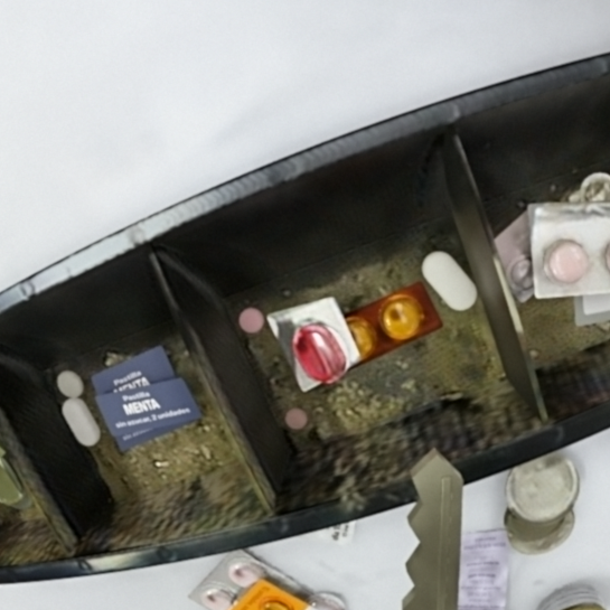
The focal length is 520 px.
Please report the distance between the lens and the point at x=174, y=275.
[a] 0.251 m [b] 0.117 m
b
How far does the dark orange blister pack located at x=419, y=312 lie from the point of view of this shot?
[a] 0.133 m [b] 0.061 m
a
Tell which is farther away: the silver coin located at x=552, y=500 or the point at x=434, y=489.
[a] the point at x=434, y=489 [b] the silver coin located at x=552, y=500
b
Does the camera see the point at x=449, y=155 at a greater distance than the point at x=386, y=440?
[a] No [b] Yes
a
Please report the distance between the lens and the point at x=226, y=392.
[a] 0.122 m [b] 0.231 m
a
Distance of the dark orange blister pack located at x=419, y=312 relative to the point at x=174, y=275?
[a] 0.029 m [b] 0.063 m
b
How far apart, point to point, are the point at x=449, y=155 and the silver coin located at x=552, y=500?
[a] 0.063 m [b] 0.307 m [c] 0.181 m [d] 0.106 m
d
